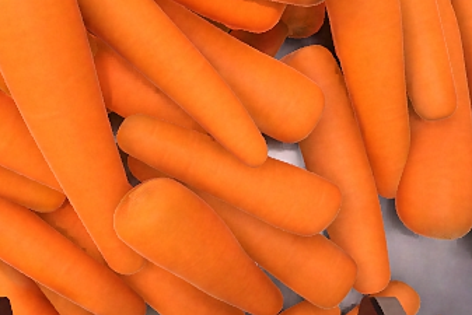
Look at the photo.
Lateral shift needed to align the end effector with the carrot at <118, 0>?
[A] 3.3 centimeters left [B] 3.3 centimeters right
A

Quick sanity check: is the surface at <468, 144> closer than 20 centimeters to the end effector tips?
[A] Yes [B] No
B

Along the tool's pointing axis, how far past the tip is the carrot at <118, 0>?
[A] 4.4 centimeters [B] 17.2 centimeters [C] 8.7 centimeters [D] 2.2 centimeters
B

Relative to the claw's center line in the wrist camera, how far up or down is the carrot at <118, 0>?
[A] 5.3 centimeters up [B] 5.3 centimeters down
A

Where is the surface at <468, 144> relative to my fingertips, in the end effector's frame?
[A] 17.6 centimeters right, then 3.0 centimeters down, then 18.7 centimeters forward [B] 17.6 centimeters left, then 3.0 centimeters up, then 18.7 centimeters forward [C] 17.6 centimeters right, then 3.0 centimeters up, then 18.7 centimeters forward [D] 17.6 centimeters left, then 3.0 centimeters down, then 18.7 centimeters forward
A

